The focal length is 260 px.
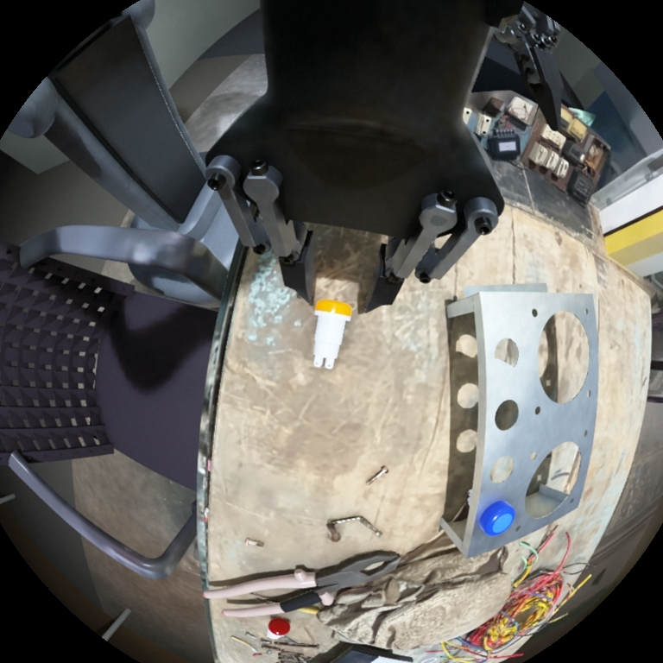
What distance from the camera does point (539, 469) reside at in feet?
0.645

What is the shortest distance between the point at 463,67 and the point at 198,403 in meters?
0.594

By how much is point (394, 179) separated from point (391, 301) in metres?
0.081

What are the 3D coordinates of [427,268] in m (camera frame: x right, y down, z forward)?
(0.038, -0.025, 0.097)

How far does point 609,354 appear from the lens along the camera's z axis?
205 mm

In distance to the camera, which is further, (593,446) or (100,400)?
(100,400)

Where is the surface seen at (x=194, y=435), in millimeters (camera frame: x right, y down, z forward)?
(-297, 226, 489)

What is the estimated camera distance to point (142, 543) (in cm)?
85.4

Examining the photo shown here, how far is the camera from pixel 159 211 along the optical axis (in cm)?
49.2

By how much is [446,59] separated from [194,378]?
583 mm

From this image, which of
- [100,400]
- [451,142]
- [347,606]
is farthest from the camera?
[100,400]

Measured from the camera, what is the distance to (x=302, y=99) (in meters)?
0.036

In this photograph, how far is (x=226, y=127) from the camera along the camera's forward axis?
1019 mm

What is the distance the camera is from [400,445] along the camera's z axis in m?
0.202

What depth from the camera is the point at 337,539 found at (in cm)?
18.6

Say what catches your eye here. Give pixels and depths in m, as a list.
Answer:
- pink handled pliers (345,577): 0.177 m
- blue indicator lamp (496,526): 0.123 m
- orange capped indicator lamp (333,312): 0.183 m

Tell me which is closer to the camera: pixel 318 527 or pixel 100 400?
pixel 318 527

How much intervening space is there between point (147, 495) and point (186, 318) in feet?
3.512
